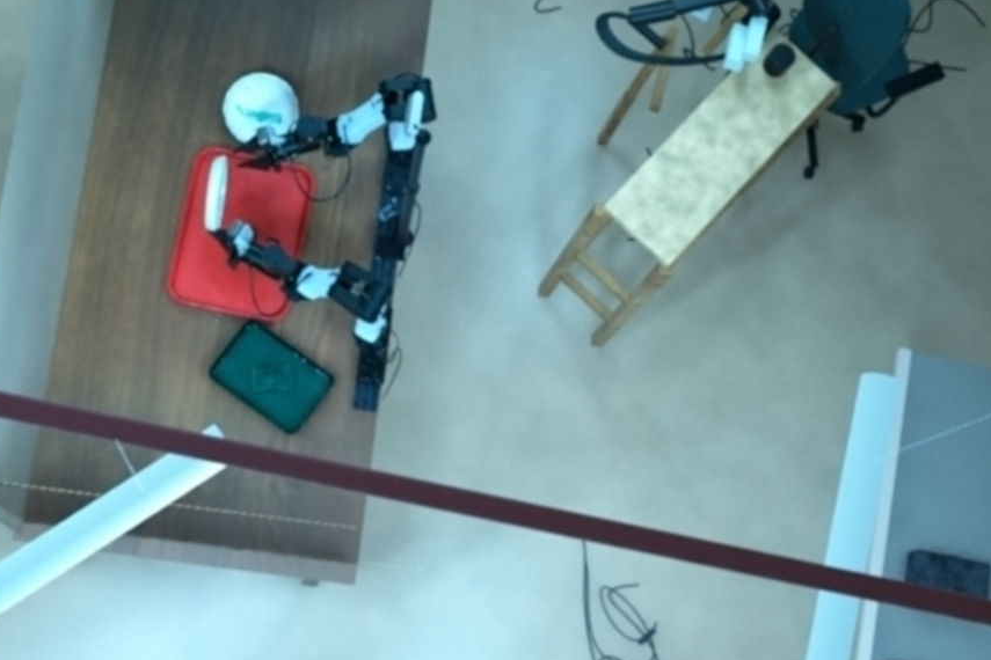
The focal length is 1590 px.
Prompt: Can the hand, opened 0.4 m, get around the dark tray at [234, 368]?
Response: yes

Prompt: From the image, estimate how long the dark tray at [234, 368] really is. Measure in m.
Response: A ruler laid along the dark tray at [234, 368] would read about 0.26 m.

